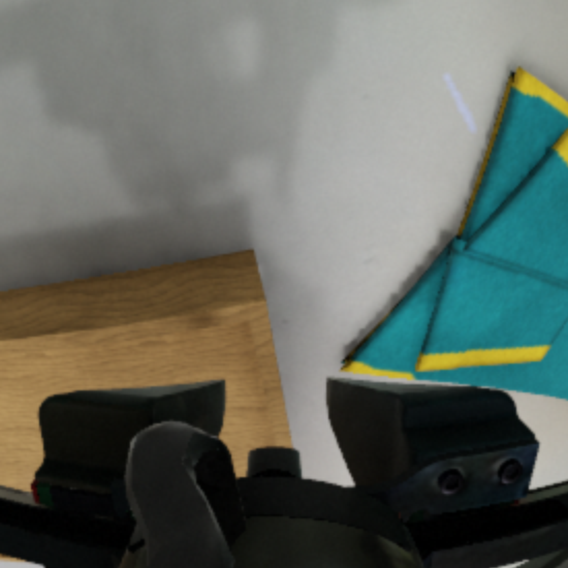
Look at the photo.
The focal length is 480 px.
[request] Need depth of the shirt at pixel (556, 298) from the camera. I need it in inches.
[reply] 10.1
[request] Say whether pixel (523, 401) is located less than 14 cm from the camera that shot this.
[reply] no
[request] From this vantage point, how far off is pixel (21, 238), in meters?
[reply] 0.191
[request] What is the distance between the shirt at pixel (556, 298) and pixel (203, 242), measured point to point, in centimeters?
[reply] 20.8
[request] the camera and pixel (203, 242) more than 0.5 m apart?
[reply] no
